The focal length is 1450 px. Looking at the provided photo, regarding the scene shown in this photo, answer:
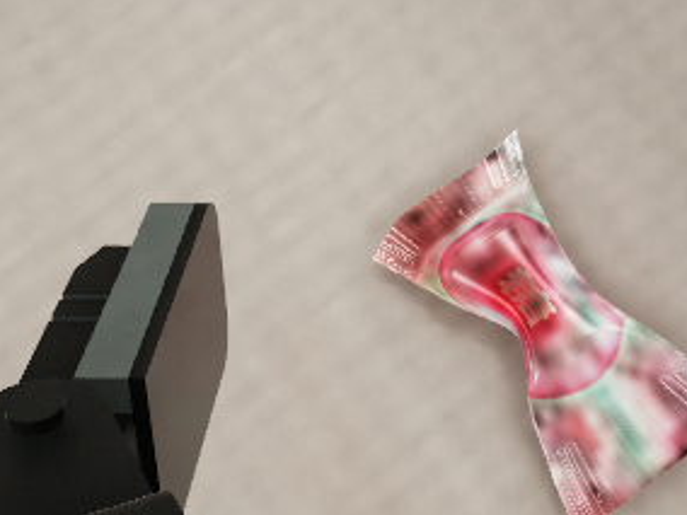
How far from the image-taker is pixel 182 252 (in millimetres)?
155

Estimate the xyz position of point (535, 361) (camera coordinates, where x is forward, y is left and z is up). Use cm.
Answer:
(32.2, -4.3, -2.3)

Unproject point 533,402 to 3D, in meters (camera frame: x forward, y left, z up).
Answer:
(0.324, -0.043, -0.033)

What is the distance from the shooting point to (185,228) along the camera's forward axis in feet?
0.52

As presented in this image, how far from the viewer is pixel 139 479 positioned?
0.12 m

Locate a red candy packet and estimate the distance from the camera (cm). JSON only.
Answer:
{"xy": [630, 429], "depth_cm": 32.8}

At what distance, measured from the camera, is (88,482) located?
0.12m

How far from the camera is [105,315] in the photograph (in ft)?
0.47

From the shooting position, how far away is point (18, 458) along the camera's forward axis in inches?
4.90

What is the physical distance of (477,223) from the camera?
1.092 feet

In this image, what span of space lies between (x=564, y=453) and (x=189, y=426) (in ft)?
0.62

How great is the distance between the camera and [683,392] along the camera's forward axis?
0.33 m

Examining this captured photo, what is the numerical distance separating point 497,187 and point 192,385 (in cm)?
19.2
